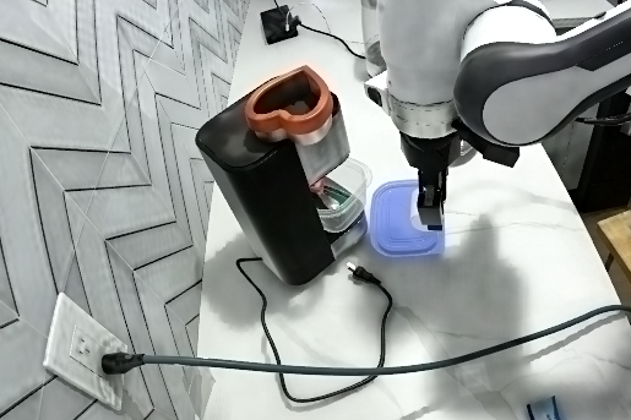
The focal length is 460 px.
### Tell me the width of the orange cookie cutter in the real world. (in cm)
9.5 centimeters

### which of the coffee maker and the orange cookie cutter does the camera see from farther away
The coffee maker

